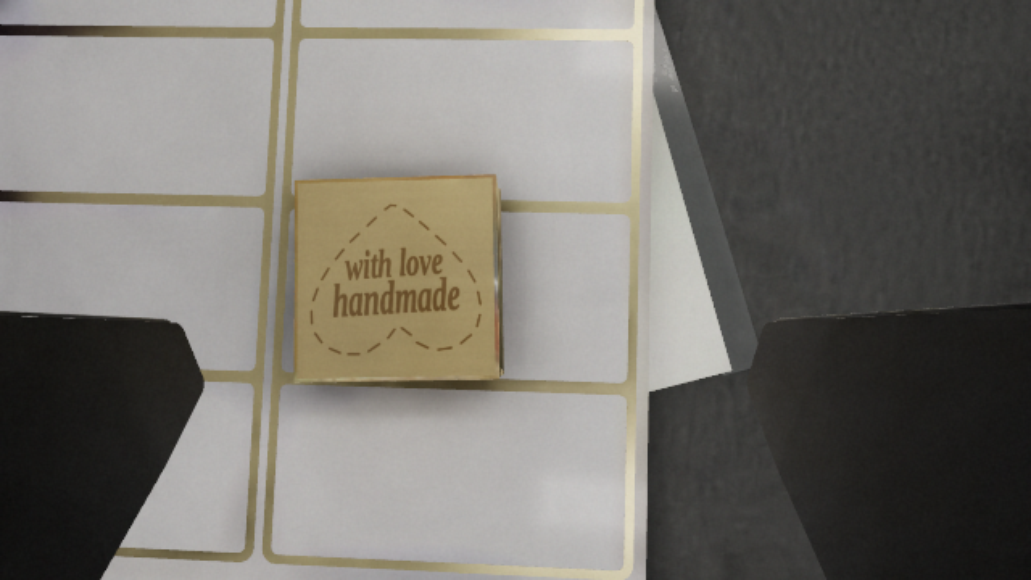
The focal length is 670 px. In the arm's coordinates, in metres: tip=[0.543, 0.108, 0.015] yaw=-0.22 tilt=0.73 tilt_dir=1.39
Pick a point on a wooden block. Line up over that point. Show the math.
Wooden block: at (419, 316)
Spot straight below the gripper: (510, 342)
Gap right in the picture ≈ -0.022 m
Gap up in the picture ≈ 0.006 m
Picture right, in the arm's axes = (cos(yaw), sin(yaw)) = (cos(-0.22), sin(-0.22)) = (0.976, -0.218)
Picture up, in the arm's axes = (-sin(yaw), cos(yaw)) = (0.218, 0.976)
Move = gap right × picture right + gap up × picture up = -0.022 × (0.976, -0.218) + 0.006 × (0.218, 0.976) = (-0.020, 0.011) m
Goal = tip + move = (0.543, 0.108) + (-0.020, 0.011) = (0.523, 0.119) m
Distance to move = √((-0.020)² + 0.011²) = 0.023 m
Lined up already (within 0.02 m)? 0.023 ≥ 0.02, so no
